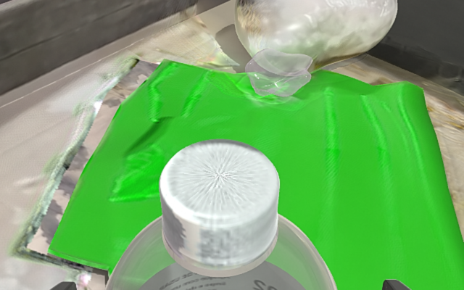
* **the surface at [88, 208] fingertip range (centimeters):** 32.2
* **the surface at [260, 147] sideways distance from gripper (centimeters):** right: 1.9
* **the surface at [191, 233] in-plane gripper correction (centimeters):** left: 0.9, then up: 0.8
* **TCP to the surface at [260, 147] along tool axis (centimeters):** 33.3
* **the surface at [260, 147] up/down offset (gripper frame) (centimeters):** down: 12.9
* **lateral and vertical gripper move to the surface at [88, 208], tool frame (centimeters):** left: 12.2, then down: 14.9
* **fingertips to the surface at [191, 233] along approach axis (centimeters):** 1.5
